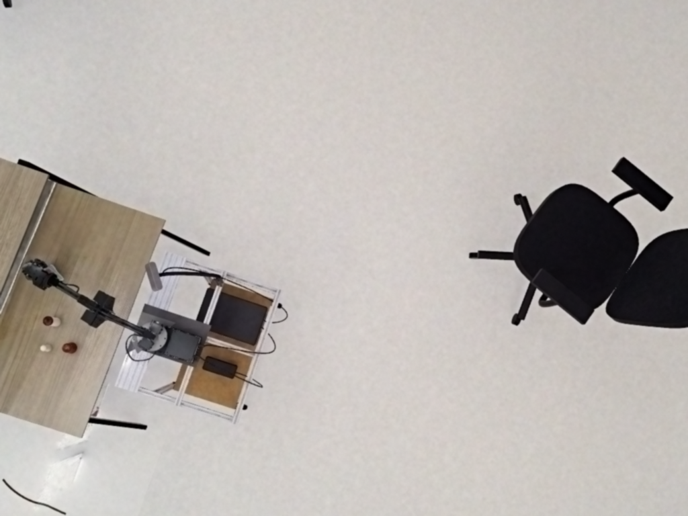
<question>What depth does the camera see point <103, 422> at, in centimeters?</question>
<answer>285 cm</answer>
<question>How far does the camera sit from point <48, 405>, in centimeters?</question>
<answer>235 cm</answer>
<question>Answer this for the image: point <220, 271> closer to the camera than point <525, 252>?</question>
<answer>yep</answer>
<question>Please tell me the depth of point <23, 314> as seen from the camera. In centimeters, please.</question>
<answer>238 cm</answer>
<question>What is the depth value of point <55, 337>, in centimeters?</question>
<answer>238 cm</answer>
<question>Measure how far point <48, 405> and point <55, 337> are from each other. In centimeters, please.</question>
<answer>23 cm</answer>
